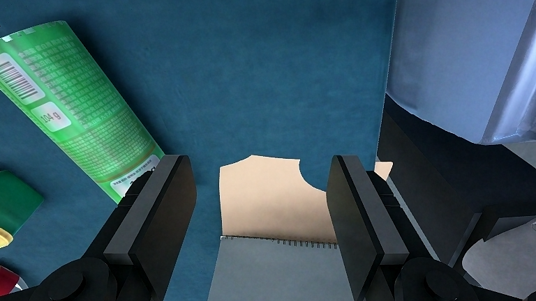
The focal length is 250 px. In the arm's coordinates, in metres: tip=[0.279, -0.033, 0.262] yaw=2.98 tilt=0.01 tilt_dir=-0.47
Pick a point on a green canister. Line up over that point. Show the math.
Green canister: pixel (88, 113)
Spot straight below the gripper: (267, 57)
Gap right in the picture ≈ -0.138 m
Gap up in the picture ≈ -0.029 m
Picture right, in the arm's axes = (cos(yaw), sin(yaw)) = (cos(2.98), sin(2.98)) = (-0.987, 0.161)
Picture up, in the arm's axes = (-sin(yaw), cos(yaw)) = (-0.161, -0.987)
Move = gap right · picture right + gap up · picture up = -0.138 · (-0.987, 0.161) + (-0.029) · (-0.161, -0.987) = (0.141, 0.006) m
Target = tip + move = (0.279, -0.033) + (0.141, 0.006) = (0.420, -0.027) m
Length of the move = √(0.141² + 0.006²) = 0.141 m
Lined up to begin with (within 0.02 m)? 0.141 ≥ 0.02, so no
